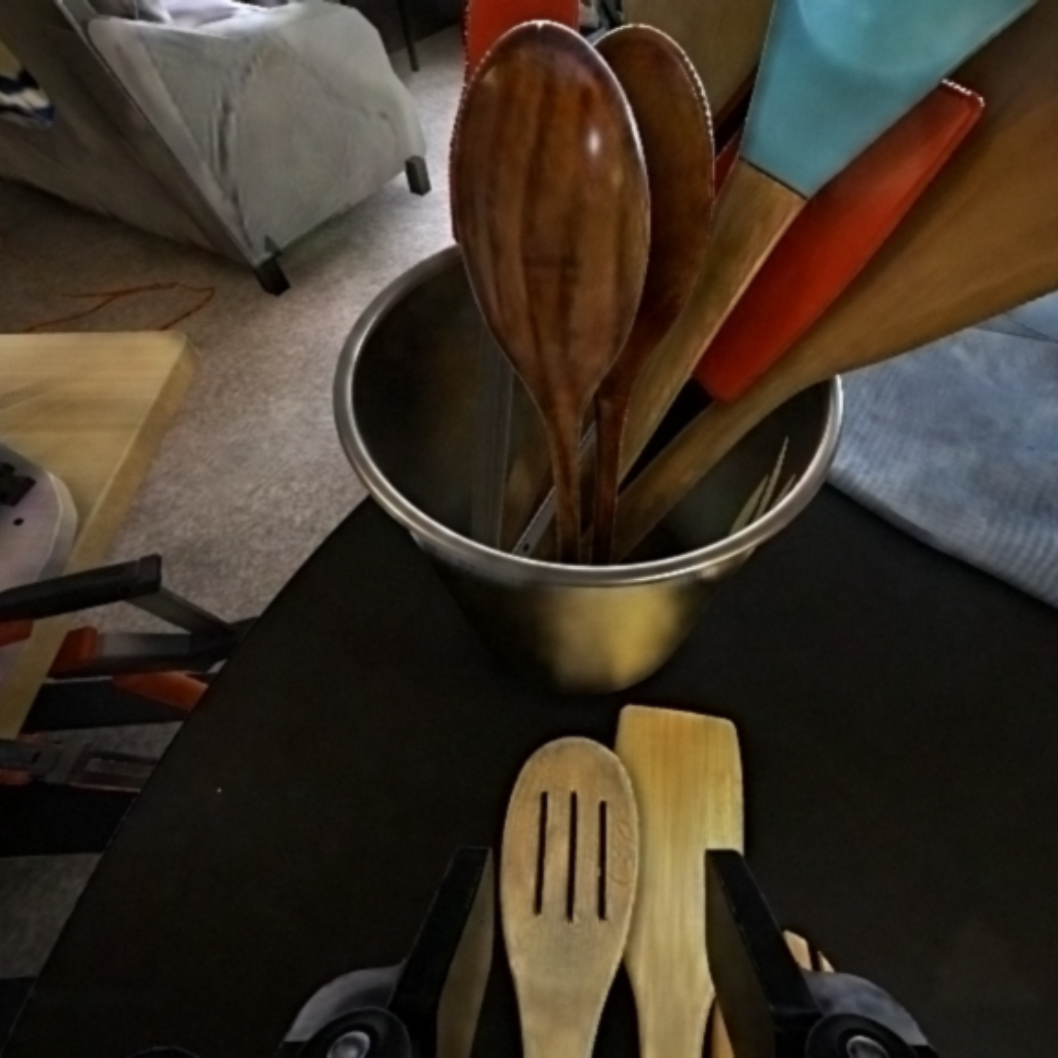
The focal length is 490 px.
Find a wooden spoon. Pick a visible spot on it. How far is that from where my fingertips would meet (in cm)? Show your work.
Where the fingertips would meet: pixel (600, 897), depth ≈ 9.6 cm
Wooden spoon: pixel (540, 252), depth ≈ 10.3 cm
Ahead = object depth − fingertip depth = 10.3 − 9.6 = 0.7 cm
Right of the fingertips ≈ -1.2 cm
Down from the fingertips ≈ -13.0 cm
Distance = √(ahead² + right² + down²) = √(0.7² + (-1.2)² + (-13.0)²) = 13.1 cm
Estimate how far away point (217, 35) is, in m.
1.230
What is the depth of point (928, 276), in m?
0.116
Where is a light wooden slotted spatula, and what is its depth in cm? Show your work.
Position in the image: (546, 961)
Edge pixels: (499, 897), (635, 897)
Span in the image = 635 − 499 = 136 px
Actual span ≈ 5.5 cm
Distance = focal length × actual span ÷ span in the image = 490 × 5.5 ÷ 136 = 19.8 cm
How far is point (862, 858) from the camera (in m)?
0.218
